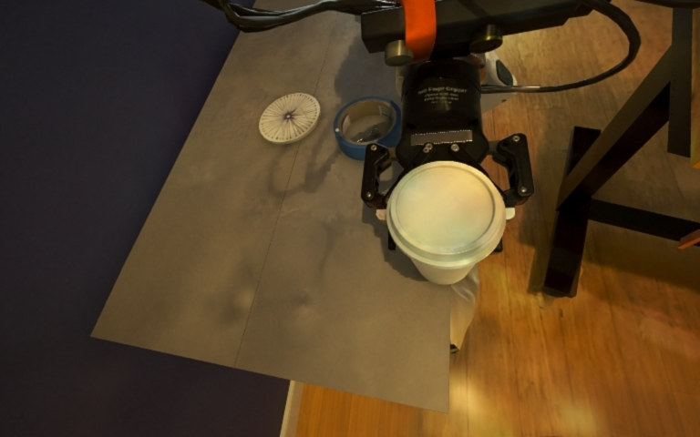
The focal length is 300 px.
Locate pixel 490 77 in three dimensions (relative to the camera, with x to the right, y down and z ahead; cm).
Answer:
(13.8, -13.8, 29.1)

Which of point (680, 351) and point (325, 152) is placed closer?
point (325, 152)

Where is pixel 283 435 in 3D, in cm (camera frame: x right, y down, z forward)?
(-19.7, 63.9, 87.4)

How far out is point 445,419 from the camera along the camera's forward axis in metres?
0.87

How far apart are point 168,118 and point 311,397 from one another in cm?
91.3

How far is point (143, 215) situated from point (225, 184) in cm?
13.5

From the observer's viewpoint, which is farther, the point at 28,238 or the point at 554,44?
the point at 554,44

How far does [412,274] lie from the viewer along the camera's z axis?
1.056ft

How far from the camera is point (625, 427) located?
771mm

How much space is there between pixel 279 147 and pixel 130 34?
0.866 feet

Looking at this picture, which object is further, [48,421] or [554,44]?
[554,44]

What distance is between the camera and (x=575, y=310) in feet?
2.99

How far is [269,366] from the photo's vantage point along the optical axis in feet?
1.03

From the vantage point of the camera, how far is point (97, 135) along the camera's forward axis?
1.280 ft

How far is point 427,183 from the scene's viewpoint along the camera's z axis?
0.24 meters

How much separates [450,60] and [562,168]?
1121 millimetres

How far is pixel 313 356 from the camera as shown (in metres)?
0.31

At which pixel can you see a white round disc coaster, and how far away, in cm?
(280, 122), 47.1 cm
